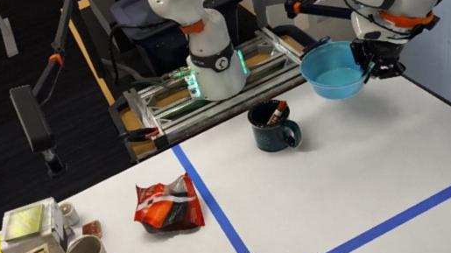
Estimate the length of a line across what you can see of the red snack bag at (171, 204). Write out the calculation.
True size ~ 14.9 cm
Edge pixels: (134, 213), (197, 198)
Size in pixels = sqrt((197 - 134)**2 + (213 - 198)**2) = 65 px
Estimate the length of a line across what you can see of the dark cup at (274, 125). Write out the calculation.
True size ~ 13.2 cm
Edge pixels: (266, 99), (282, 150)
Size in pixels = sqrt((282 - 266)**2 + (150 - 99)**2) = 53 px
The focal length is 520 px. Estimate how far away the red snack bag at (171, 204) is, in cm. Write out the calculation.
Depth = focal length * true size / size in pixels = 520 * 14.9 / 65 = 119.2 cm
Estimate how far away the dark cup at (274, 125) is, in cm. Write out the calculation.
Depth = focal length * true size / size in pixels = 520 * 13.2 / 53 = 129.5 cm
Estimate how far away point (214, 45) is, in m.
1.37
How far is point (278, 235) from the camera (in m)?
1.11
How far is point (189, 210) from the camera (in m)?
1.19
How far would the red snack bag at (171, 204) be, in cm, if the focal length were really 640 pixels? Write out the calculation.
Depth = focal length * true size / size in pixels = 640 * 14.9 / 65 = 146.7 cm
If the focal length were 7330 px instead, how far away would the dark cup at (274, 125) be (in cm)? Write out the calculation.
Depth = focal length * true size / size in pixels = 7330 * 13.2 / 53 = 1825.6 cm
